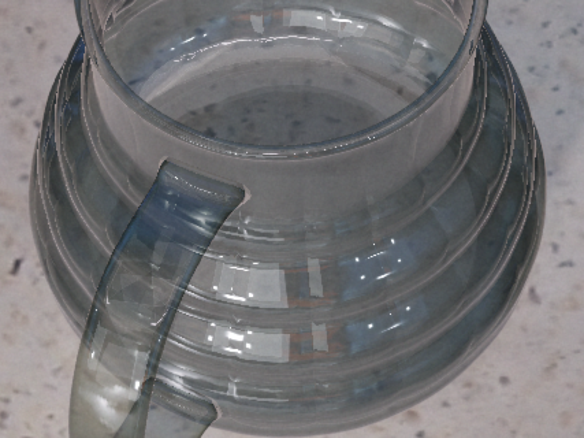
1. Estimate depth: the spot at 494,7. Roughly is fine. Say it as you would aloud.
Fifty-five centimetres.
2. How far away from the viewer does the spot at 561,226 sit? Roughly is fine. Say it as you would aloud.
Fifty-three centimetres.
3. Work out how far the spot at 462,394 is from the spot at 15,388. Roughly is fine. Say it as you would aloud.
Nine centimetres.
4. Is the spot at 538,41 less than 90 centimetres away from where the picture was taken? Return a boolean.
True
